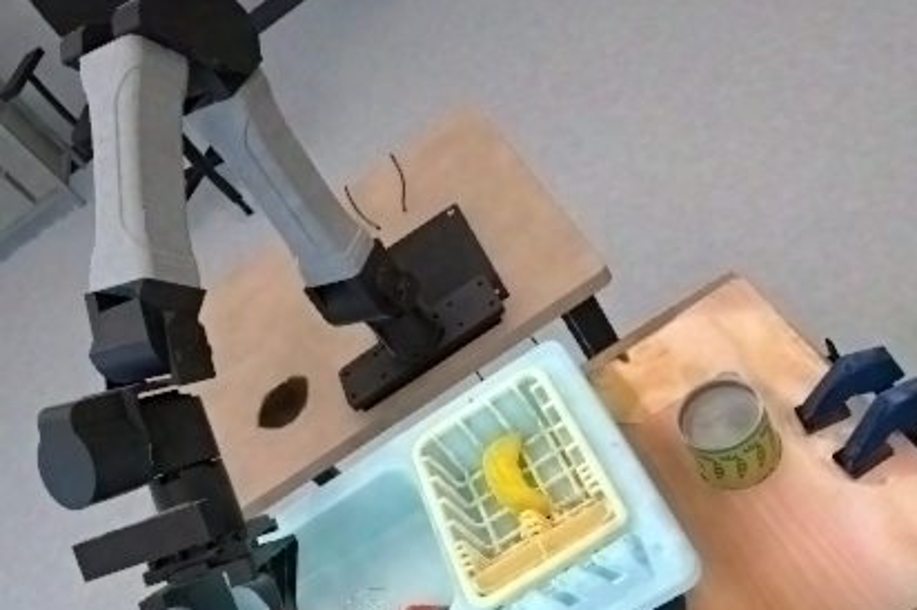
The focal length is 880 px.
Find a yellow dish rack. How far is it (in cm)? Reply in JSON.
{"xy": [517, 575], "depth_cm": 60.6}
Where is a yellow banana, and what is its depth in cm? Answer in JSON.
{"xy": [508, 470], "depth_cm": 70.2}
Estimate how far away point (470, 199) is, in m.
1.10
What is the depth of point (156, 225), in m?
0.63
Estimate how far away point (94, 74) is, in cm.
64.3
